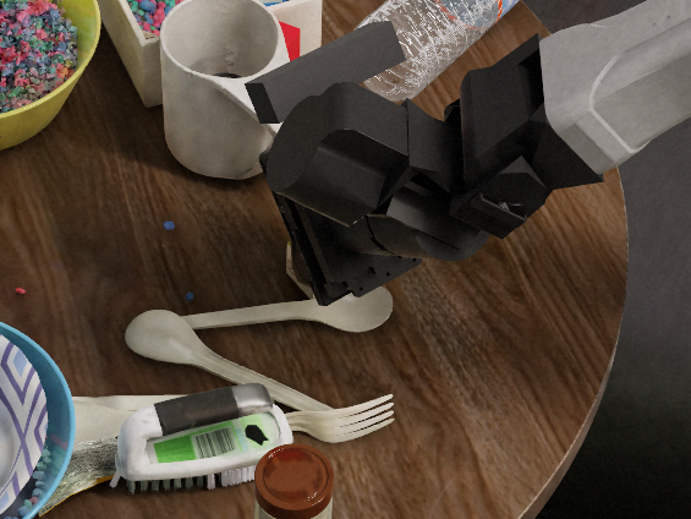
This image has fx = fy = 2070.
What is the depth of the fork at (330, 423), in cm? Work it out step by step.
Real size ~ 6.1 cm
Opposite edges: (295, 430), (393, 413)
Size in pixels = sqrt((393 - 295)**2 + (430 - 413)**2) = 99 px
Distance from the camera = focal length * real size / size in pixels = 2070 * 6.1 / 99 = 127.5 cm
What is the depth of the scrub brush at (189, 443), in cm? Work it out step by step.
Real size ~ 10.5 cm
Opposite edges: (115, 459), (288, 424)
Size in pixels = sqrt((288 - 115)**2 + (459 - 424)**2) = 177 px
Distance from the camera = focal length * real size / size in pixels = 2070 * 10.5 / 177 = 122.8 cm
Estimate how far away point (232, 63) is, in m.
1.410
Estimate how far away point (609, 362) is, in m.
1.309
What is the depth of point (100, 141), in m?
1.414
